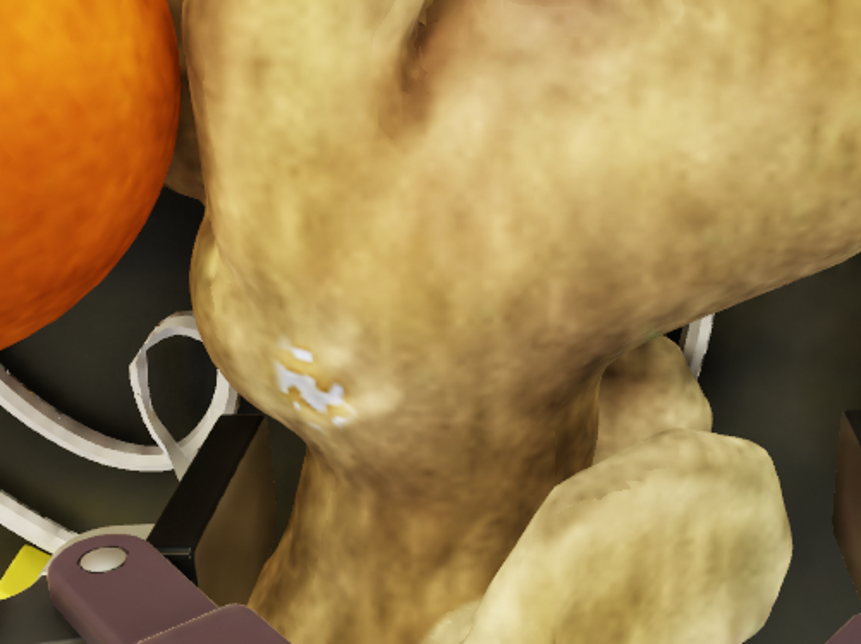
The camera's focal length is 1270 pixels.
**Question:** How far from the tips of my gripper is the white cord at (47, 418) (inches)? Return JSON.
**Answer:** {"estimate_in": 3.5}

